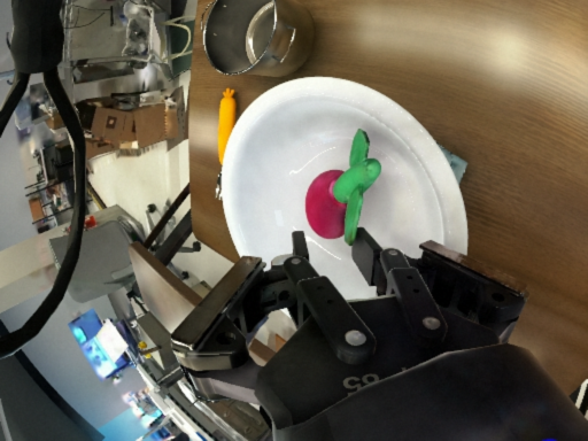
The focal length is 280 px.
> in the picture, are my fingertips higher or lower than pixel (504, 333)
higher
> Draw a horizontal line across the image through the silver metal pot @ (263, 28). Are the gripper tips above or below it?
below
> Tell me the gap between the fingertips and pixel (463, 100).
15.9 centimeters
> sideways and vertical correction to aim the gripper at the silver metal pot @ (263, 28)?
left by 4.3 centimeters, up by 18.6 centimeters
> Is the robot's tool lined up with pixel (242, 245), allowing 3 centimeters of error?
no
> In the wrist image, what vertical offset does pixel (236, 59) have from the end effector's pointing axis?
up by 14.7 centimeters
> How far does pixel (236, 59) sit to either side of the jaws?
left by 7.2 centimeters
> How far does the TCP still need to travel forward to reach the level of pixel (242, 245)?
8.4 centimeters
